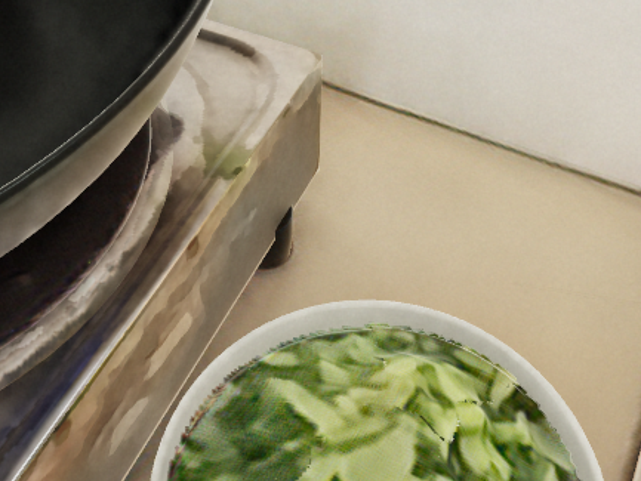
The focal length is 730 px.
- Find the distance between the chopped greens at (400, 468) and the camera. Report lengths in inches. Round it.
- 9 in
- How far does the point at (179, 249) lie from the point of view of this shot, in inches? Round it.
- 11 in
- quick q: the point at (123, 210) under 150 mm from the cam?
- no
